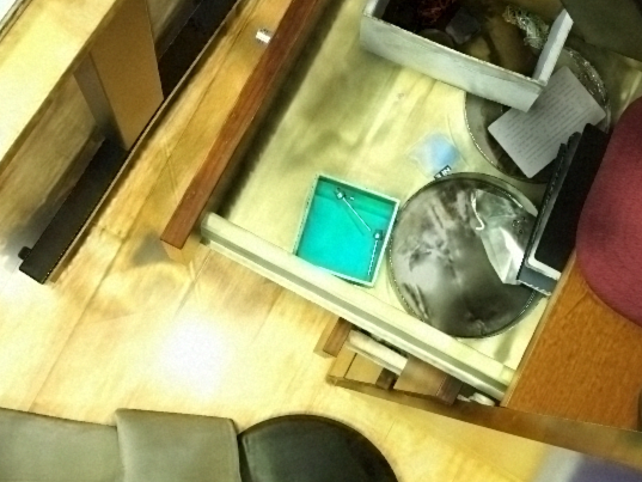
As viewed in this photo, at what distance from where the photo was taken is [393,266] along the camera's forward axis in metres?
0.828

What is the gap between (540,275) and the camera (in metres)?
0.797

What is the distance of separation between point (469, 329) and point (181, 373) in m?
1.021

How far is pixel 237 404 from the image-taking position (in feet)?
5.823

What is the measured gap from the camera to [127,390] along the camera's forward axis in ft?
5.784

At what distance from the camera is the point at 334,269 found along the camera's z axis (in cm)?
82.3

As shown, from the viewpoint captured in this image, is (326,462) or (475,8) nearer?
(475,8)

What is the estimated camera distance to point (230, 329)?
5.867 feet

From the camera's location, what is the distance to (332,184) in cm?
83.1

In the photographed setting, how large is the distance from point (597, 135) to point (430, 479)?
108.5 cm

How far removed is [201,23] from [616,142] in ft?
3.707

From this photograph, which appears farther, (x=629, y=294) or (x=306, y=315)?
(x=306, y=315)

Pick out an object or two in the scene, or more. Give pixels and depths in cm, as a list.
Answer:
- small teal box (323, 224): 82.7 cm

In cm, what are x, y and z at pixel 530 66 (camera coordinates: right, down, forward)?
(16.8, -14.0, 84.4)

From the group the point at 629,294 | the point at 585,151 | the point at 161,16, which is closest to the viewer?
the point at 629,294

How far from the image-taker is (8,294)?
176.5 cm

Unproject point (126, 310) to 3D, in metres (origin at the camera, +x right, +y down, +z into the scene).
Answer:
(-0.328, 0.117, 1.778)

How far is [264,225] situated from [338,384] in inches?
37.23
